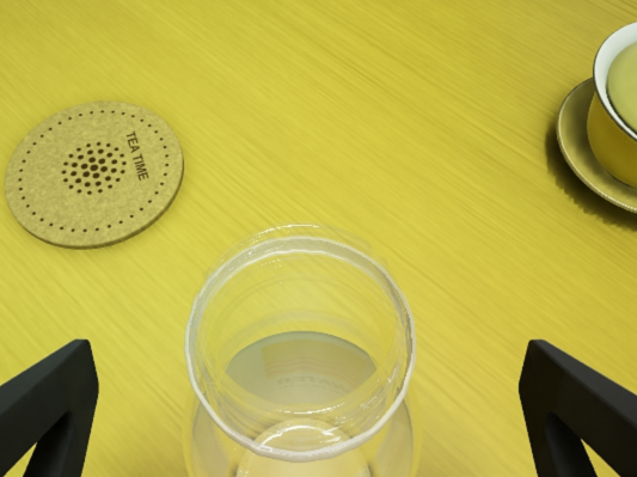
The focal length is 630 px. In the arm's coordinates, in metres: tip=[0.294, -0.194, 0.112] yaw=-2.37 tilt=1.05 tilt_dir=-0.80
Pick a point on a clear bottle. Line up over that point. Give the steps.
Clear bottle: at (293, 384)
Going straight down, the gripper lands at: (307, 469)
Offset right in the picture ≈ -0.005 m
Offset up in the picture ≈ 0.025 m
Picture right, in the arm's axes = (cos(yaw), sin(yaw)) = (cos(-2.37), sin(-2.37)) = (-0.717, -0.697)
Picture up, in the arm's axes = (-sin(yaw), cos(yaw)) = (0.697, -0.717)
Move = offset right × picture right + offset up × picture up = -0.005 × (-0.717, -0.697) + 0.025 × (0.697, -0.717) = (0.021, -0.014) m
Goal = tip + move = (0.294, -0.194) + (0.021, -0.014) = (0.315, -0.208) m
Distance to move = √(0.021² + (-0.014)²) = 0.025 m
Lined up already (within 0.02 m)? 0.025 ≥ 0.02, so no
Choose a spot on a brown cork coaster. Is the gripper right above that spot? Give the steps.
Brown cork coaster: at (122, 159)
Going straight down, the gripper lands at: (307, 469)
Offset right in the picture ≈ -0.100 m
Offset up in the picture ≈ 0.163 m
Picture right, in the arm's axes = (cos(yaw), sin(yaw)) = (cos(-2.37), sin(-2.37)) = (-0.717, -0.697)
Picture up, in the arm's axes = (-sin(yaw), cos(yaw)) = (0.697, -0.717)
Move = offset right × picture right + offset up × picture up = -0.100 × (-0.717, -0.697) + 0.163 × (0.697, -0.717) = (0.185, -0.047) m
Goal = tip + move = (0.294, -0.194) + (0.185, -0.047) = (0.479, -0.241) m
Distance to move = √(0.185² + (-0.047)²) = 0.191 m
Lined up (within 0.02 m)? 0.191 ≥ 0.02, so no
